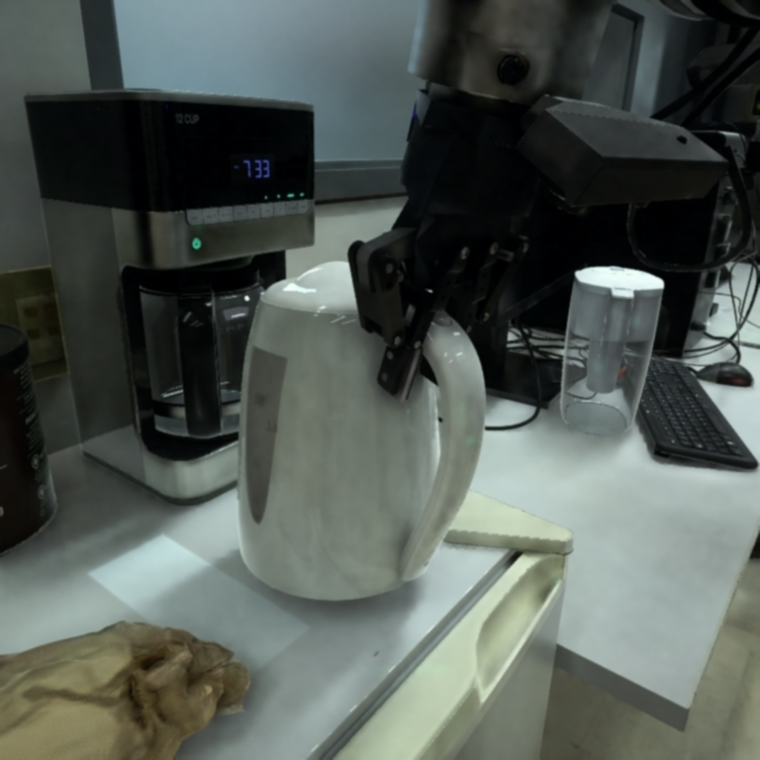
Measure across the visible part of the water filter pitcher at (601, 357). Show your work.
Real size: about 13.3 cm
Edge pixels: (564, 352), (647, 365)
Size in pixels = sqrt((647 - 564)^2 + (365 - 352)^2) = 84 px
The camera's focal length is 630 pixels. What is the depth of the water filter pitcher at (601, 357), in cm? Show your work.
Depth = focal length * real size / size in pixels = 630 * 13.3 / 84 = 99.8 cm
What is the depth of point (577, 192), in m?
0.24
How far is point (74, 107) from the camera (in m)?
0.52
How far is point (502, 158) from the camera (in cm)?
30.3
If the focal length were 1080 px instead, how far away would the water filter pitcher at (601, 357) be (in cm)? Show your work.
Depth = focal length * real size / size in pixels = 1080 * 13.3 / 84 = 171.0 cm
